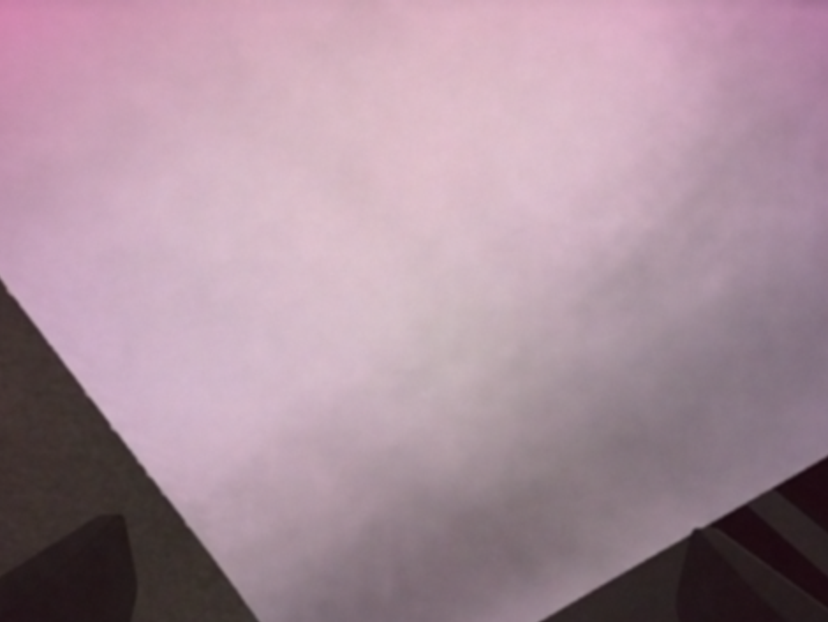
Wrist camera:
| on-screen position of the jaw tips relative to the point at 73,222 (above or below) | below |
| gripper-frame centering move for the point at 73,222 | 4.5 in left, 0.8 in down |
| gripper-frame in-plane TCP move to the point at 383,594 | 0.7 in left, 7.3 in down |
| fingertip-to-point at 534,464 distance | 9.5 in |
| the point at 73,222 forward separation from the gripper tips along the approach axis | 6.8 in |
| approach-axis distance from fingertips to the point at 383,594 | 6.6 in |
